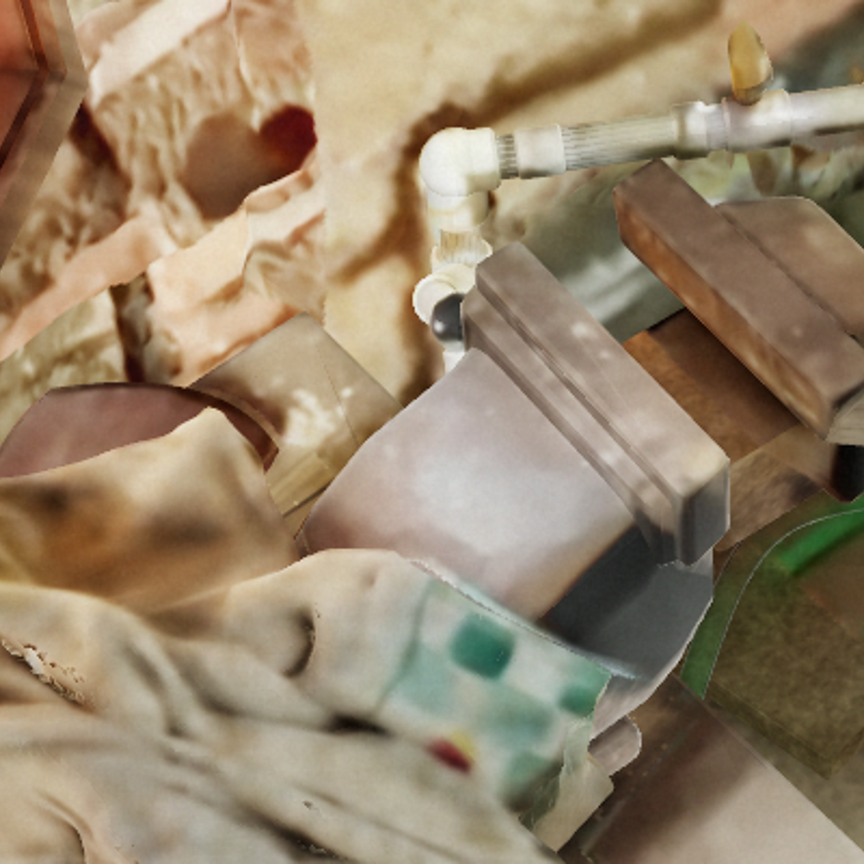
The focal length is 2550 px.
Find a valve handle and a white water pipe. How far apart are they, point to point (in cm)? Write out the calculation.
Valve handle: pixel (744, 63), depth ≈ 130.7 cm
White water pipe: pixel (545, 152), depth ≈ 132.6 cm
Gap in the image plane ≈ 11.0 cm
Depth gap = 132.6 - 130.7 = 1.9 cm
Straight-line distance = √(gap in the image plane² + depth gap²) = √(11.0² + 1.9²) = 11.2 cm
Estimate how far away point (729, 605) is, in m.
1.604
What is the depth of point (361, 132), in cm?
130.3
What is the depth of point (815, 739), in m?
1.556
